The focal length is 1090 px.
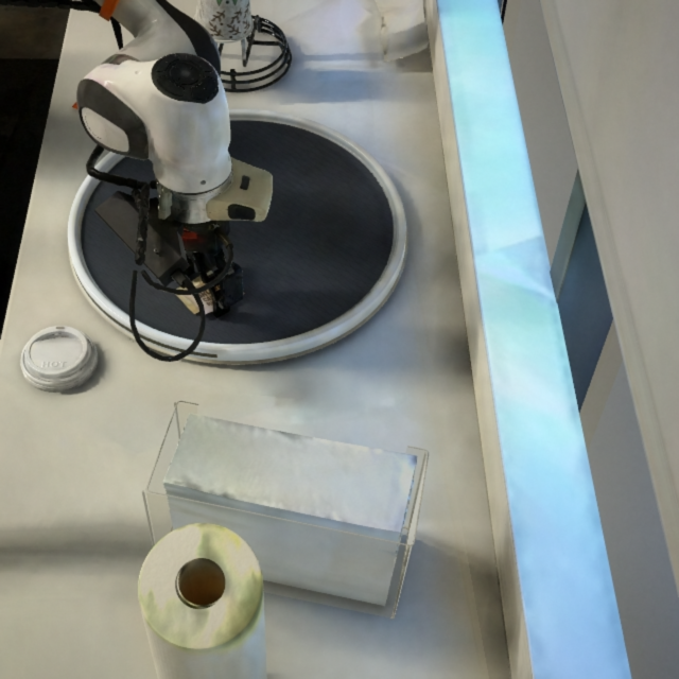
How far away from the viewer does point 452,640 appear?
1.133 meters

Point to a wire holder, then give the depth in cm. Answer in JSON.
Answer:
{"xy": [284, 53], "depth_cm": 169.4}

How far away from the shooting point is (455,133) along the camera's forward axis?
1.480m

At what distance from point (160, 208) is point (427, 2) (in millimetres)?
788

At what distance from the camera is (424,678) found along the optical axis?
1.107 meters

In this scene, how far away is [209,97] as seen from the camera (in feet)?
3.663

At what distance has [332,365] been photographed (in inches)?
53.25

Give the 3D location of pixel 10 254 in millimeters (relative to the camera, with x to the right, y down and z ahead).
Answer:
(-790, -205, 2610)

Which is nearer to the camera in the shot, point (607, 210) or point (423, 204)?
point (607, 210)

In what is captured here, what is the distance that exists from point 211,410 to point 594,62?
588 millimetres

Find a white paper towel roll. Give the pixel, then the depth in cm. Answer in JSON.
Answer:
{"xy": [196, 598], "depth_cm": 92.8}

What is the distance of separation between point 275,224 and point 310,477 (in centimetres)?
52.6

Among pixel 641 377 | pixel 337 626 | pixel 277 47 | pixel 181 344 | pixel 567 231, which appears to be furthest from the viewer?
pixel 277 47

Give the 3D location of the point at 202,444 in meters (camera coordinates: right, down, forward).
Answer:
(-0.135, 0.102, 1.065)

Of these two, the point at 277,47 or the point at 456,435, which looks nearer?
the point at 456,435

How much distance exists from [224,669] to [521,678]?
336mm

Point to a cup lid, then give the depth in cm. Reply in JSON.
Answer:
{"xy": [67, 351], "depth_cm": 132.2}

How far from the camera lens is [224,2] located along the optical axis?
152.7cm

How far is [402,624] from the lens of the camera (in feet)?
3.749

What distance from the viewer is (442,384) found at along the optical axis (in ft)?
4.394
